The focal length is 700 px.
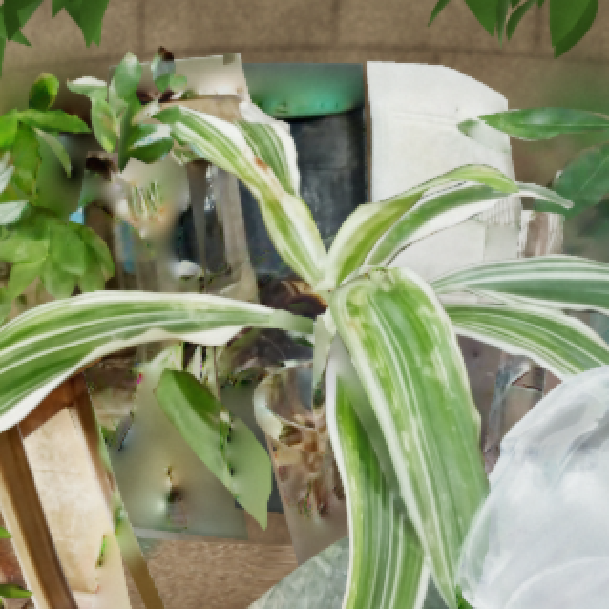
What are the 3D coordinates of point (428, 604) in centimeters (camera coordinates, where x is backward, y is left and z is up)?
(-42.9, -7.9, -19.8)

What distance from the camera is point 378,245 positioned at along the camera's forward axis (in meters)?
0.683

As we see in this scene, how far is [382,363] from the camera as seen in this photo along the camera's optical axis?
0.411 m

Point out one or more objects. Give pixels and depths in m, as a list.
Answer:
- potted plant (384,453): 0.393 m

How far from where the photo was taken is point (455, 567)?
1.192 ft

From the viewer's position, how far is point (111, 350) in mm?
449

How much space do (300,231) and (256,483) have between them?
0.233m

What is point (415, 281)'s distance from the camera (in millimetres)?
470

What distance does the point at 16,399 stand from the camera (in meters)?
0.410

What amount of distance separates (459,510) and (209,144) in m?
0.444

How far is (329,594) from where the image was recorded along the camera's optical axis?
0.445 metres

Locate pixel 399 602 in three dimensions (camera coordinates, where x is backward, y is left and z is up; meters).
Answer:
(-0.342, -0.047, -0.156)

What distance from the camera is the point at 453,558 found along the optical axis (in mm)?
365
